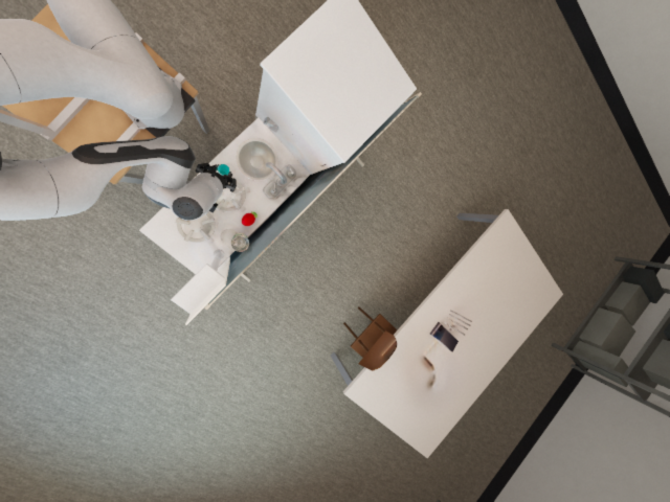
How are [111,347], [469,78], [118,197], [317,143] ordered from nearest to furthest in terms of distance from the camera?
[317,143], [118,197], [111,347], [469,78]

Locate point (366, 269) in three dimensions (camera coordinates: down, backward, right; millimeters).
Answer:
(121, -1914, 211)

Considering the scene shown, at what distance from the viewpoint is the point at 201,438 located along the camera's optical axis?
176.3 centimetres

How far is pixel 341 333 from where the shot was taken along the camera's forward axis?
1936 mm

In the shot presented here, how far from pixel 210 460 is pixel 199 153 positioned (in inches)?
72.57

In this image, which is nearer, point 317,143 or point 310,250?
point 317,143

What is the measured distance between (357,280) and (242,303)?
0.73m

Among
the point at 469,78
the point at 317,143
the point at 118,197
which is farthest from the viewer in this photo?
the point at 469,78

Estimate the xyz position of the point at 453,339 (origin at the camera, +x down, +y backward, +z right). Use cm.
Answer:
(49.1, -160.6, 65.9)

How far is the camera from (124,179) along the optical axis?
98.0 centimetres

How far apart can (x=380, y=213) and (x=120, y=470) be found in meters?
2.14

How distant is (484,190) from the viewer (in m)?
2.10

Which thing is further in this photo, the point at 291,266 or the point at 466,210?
the point at 466,210

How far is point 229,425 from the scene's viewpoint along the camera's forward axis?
180.3 centimetres

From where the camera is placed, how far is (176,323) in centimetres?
161.0

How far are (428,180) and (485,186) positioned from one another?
481mm

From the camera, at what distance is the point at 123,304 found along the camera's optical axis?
1.51 meters

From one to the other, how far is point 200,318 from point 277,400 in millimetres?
740

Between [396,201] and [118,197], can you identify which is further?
[396,201]

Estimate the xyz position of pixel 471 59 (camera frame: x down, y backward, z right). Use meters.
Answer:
(-1.256, -1.893, 0.894)

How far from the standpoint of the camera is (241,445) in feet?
6.07

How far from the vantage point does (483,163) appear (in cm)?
205.6

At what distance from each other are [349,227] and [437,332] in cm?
79.9
